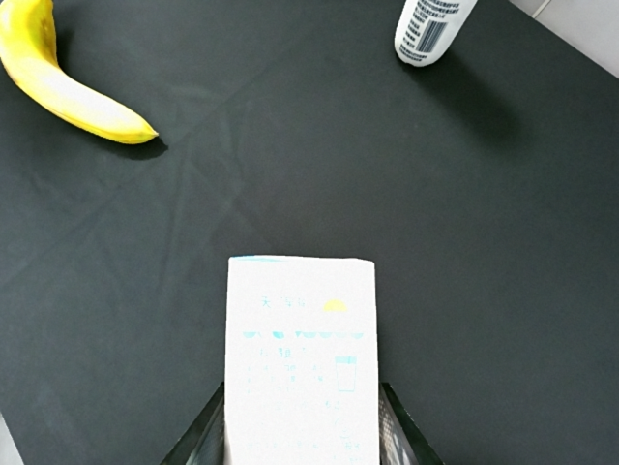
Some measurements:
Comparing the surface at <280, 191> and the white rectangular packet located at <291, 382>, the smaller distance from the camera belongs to the white rectangular packet located at <291, 382>.
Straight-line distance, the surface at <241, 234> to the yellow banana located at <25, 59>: 0.226 meters.
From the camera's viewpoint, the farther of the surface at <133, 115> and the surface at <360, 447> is the surface at <133, 115>.
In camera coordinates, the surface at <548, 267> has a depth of 0.178 meters.
